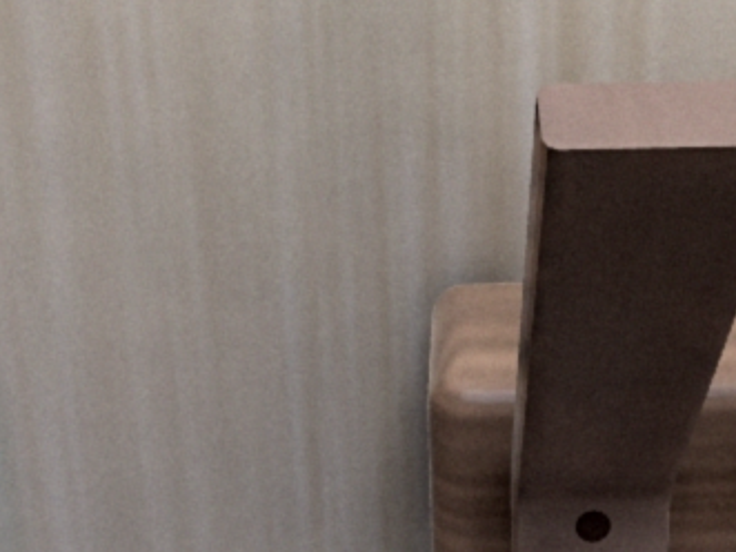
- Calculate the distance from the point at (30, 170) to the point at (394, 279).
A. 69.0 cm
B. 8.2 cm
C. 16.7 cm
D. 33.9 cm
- B
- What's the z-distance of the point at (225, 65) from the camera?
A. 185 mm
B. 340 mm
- A
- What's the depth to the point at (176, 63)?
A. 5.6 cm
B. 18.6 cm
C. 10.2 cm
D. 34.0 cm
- B
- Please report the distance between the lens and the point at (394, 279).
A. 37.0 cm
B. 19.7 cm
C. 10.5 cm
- B
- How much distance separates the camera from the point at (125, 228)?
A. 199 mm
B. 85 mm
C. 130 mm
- A
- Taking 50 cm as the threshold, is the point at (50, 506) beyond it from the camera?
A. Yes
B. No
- B
